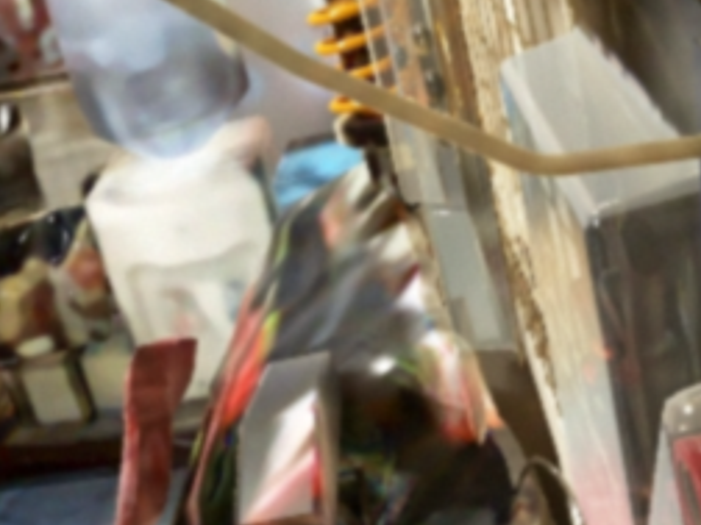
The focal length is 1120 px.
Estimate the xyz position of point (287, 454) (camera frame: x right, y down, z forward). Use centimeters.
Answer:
(-3.0, 9.0, 53.0)

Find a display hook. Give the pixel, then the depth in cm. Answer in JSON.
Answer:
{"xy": [290, 62], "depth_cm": 15.2}

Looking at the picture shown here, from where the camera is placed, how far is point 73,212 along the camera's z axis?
5.361ft

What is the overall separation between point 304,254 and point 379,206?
7.1 cm

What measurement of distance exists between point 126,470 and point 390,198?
360 millimetres

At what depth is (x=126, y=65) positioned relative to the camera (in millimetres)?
1463

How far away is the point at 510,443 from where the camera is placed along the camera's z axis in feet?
2.35

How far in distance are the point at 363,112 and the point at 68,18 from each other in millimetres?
725

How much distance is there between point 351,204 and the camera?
908mm

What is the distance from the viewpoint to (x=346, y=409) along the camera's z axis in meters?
0.68

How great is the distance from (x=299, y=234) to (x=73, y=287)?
2.548 ft

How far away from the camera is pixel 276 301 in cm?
83.3

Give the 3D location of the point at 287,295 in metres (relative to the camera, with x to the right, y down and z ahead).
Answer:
(-0.048, 0.025, 0.834)

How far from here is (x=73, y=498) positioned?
1735 millimetres

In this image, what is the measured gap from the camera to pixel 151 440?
644 mm
